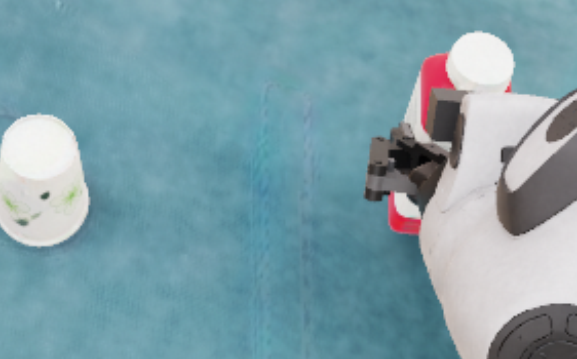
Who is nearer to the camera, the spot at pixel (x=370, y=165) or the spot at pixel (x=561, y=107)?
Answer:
the spot at pixel (x=561, y=107)
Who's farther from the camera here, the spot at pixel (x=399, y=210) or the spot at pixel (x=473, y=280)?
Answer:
the spot at pixel (x=399, y=210)
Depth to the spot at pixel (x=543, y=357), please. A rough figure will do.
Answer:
30 inches
